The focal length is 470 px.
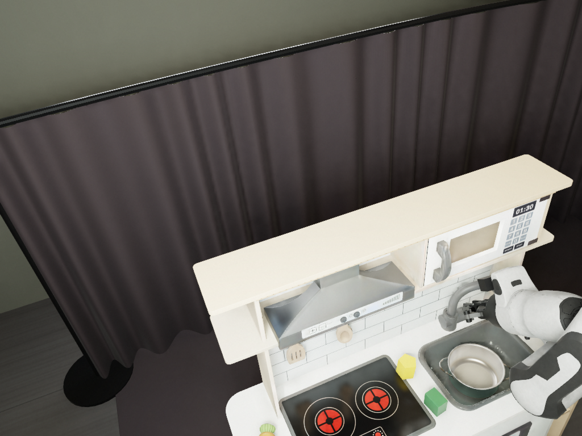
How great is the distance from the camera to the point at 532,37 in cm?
169.9

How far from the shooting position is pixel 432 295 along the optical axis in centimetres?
110.5

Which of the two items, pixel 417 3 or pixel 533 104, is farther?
pixel 417 3

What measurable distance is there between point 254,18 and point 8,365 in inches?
66.52

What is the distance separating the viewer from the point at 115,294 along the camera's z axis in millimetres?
1686

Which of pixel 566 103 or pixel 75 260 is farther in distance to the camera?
pixel 566 103

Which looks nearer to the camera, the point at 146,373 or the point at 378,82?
the point at 378,82

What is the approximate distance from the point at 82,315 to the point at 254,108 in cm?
93.1

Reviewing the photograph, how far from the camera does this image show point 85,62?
170.2cm

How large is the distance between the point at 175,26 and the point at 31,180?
811 millimetres

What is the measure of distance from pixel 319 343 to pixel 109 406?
1.048 meters

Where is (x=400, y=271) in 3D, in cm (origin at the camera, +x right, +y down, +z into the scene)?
(22.1, 10.7, 94.5)

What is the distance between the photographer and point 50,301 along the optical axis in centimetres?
215.2

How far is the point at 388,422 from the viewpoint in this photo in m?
0.969

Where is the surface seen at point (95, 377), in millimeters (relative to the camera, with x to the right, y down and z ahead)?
(-741, 606, 1783)

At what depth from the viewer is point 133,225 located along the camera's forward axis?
1557 millimetres

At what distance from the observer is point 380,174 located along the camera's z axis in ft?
6.030

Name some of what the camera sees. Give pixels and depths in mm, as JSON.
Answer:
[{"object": "green block", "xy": [440, 401], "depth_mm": 960}, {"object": "pot", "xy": [485, 369], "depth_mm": 1112}, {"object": "faucet", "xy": [445, 325], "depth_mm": 1119}, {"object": "tap spout", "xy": [455, 300], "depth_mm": 1080}, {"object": "microwave door", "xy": [446, 256], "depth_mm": 839}, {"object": "yellow block", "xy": [402, 365], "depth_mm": 1027}]
